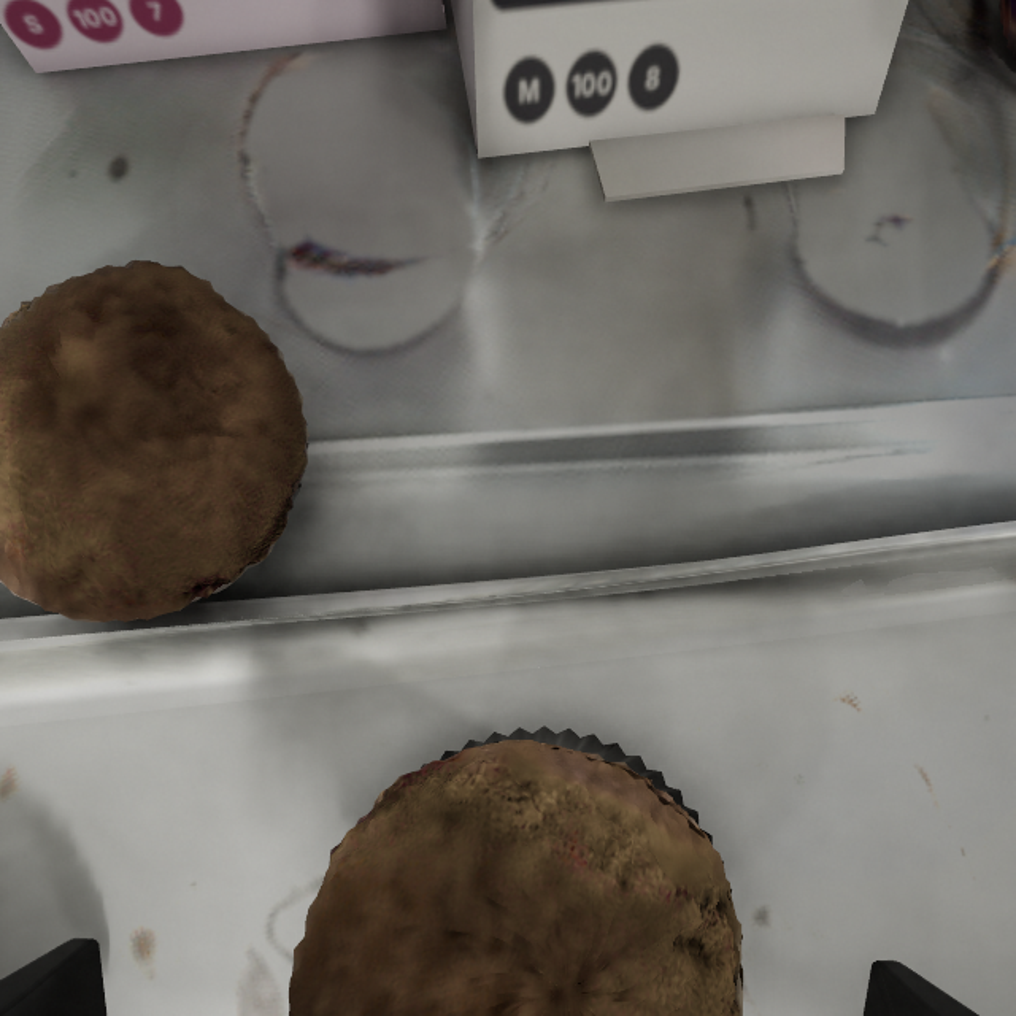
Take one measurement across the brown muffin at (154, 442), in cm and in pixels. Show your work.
Physical size ≈ 7.2 cm
Endpoints: (154, 262), (154, 617)
Size in the image = 617 - 262 = 355 px
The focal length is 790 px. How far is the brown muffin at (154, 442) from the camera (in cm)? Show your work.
Depth = focal length * physical size / size in the image = 790 * 7.2 / 355 = 16.0 cm
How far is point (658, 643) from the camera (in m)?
0.183
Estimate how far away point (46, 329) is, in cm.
14.7
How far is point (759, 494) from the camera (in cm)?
19.6
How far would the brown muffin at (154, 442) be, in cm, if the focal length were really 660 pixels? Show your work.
Depth = focal length * physical size / size in the image = 660 * 7.2 / 355 = 13.4 cm
